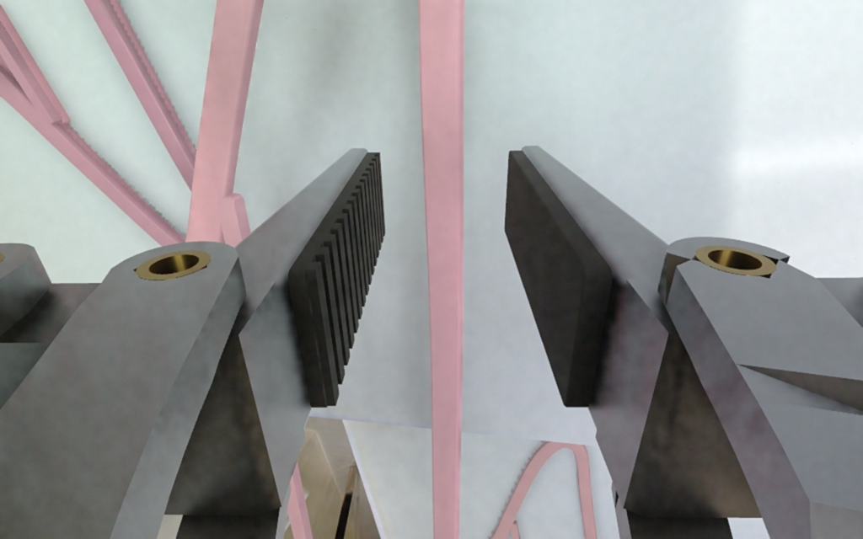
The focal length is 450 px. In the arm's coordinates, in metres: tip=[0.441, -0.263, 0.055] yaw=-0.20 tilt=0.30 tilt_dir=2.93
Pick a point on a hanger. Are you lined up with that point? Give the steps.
Hanger: at (16, 90)
Where the gripper would land: (449, 188)
Gap right in the picture: about -0.230 m
Gap up in the picture: about 0.016 m
Picture right, in the arm's axes = (cos(yaw), sin(yaw)) = (cos(-0.20), sin(-0.20)) = (0.980, -0.199)
Picture up, in the arm's axes = (-sin(yaw), cos(yaw)) = (0.199, 0.980)
Move = gap right * picture right + gap up * picture up = -0.230 * (0.980, -0.199) + 0.016 * (0.199, 0.980) = (-0.222, 0.061) m
New position = tip + move = (0.441, -0.263) + (-0.222, 0.061) = (0.219, -0.202) m
Length of the move = sqrt((-0.222)^2 + 0.061^2) = 0.230 m
Lined up (within 0.02 m)? 0.230 >= 0.02, so no
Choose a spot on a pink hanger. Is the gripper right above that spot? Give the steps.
Pink hanger: at (520, 490)
Where the gripper would land: (449, 188)
Gap right in the picture: about 0.017 m
Gap up in the picture: about -0.303 m
Picture right, in the arm's axes = (cos(yaw), sin(yaw)) = (cos(-0.20), sin(-0.20)) = (0.980, -0.199)
Picture up, in the arm's axes = (-sin(yaw), cos(yaw)) = (0.199, 0.980)
Move = gap right * picture right + gap up * picture up = 0.017 * (0.980, -0.199) + (-0.303) * (0.199, 0.980) = (-0.044, -0.300) m
New position = tip + move = (0.441, -0.263) + (-0.044, -0.300) = (0.397, -0.563) m
Length of the move = sqrt((-0.044)^2 + (-0.300)^2) = 0.303 m
Lined up (within 0.02 m)? 0.303 >= 0.02, so no
